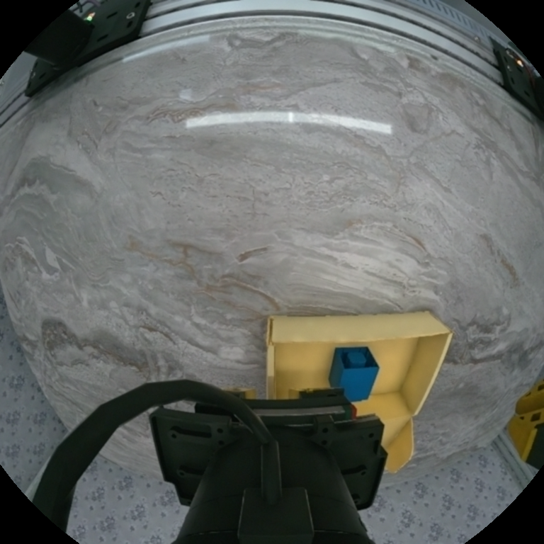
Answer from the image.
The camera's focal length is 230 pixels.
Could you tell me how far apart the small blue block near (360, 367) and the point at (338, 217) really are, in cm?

About 12.1 centimetres.

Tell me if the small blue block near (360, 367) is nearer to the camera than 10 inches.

Yep.

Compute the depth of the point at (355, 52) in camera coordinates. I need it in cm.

About 12.0 centimetres.

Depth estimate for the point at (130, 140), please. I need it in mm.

About 146 millimetres.

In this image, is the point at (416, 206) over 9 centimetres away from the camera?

Yep.

